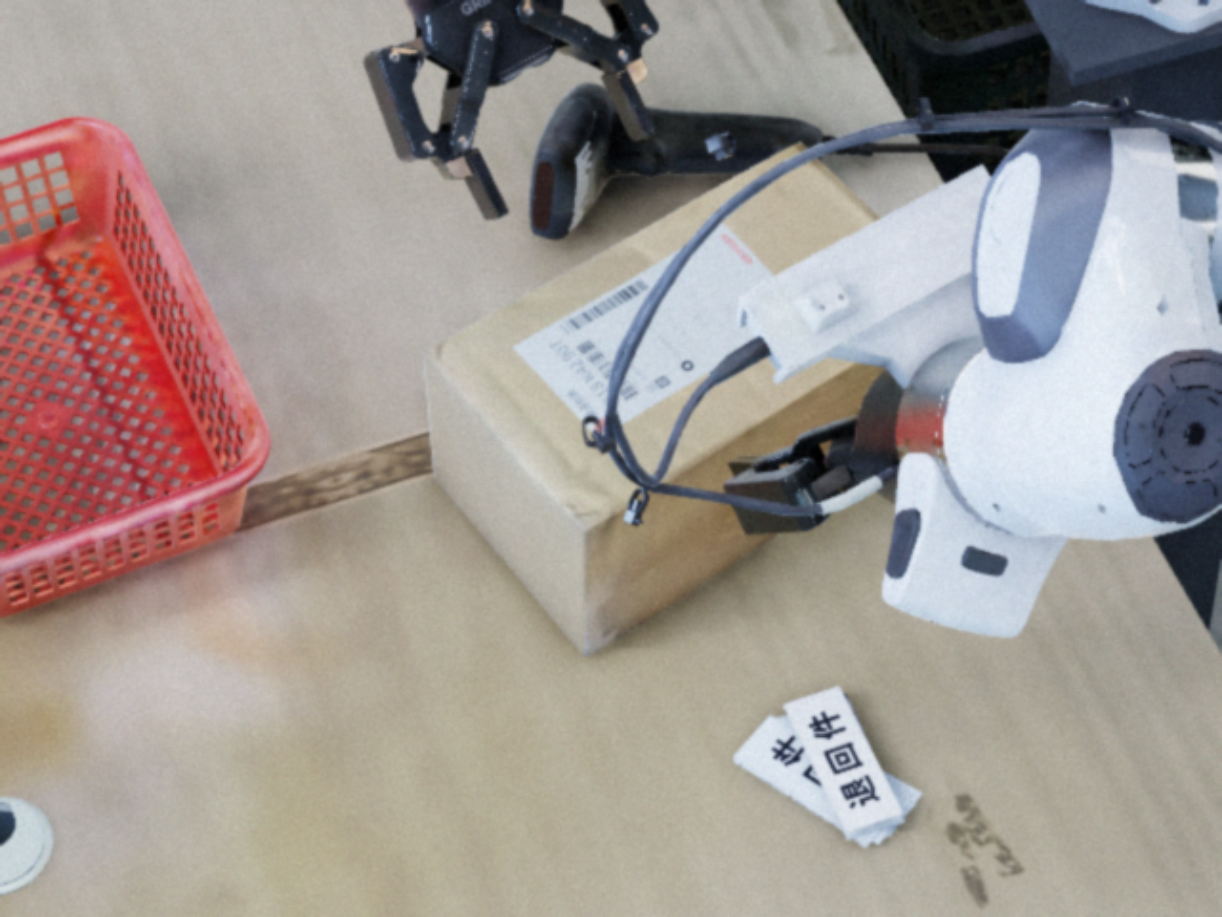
**the white return label at (x=820, y=736) how wide
Reply in plain English.**
Approximately 0.03 metres.

